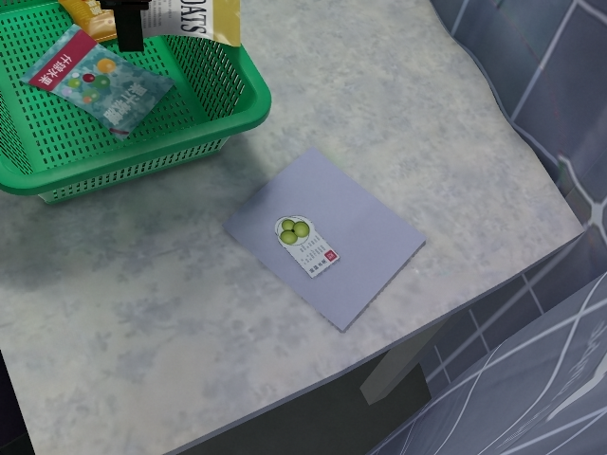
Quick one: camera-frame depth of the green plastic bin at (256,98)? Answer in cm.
62.7 centimetres
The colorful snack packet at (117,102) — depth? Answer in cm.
70.5 centimetres
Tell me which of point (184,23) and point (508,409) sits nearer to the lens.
Point (508,409)
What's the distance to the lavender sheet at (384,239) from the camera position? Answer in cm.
68.6 centimetres
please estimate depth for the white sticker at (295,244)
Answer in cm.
66.6 centimetres
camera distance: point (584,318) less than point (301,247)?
Yes
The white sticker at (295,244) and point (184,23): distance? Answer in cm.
23.6 centimetres
